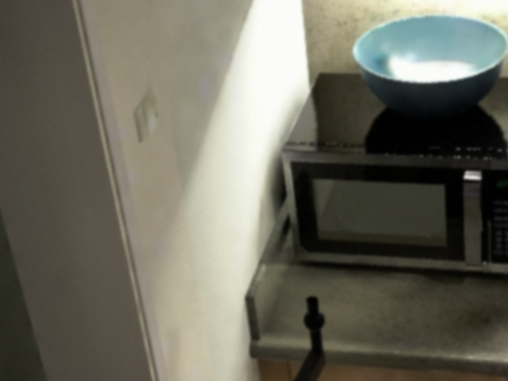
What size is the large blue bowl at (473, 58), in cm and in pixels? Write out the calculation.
True size ~ 26.5 cm
Edge pixels: (358, 67), (502, 67)
Size in the image = 502 - 358 = 144 px
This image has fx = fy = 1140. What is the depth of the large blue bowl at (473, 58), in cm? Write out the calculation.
Depth = focal length * true size / size in the image = 1140 * 26.5 / 144 = 209.8 cm
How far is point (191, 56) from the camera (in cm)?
173.8
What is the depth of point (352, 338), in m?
2.102
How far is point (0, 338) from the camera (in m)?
2.700
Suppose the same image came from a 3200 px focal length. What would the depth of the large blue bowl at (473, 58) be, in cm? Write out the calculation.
Depth = focal length * true size / size in the image = 3200 * 26.5 / 144 = 588.9 cm
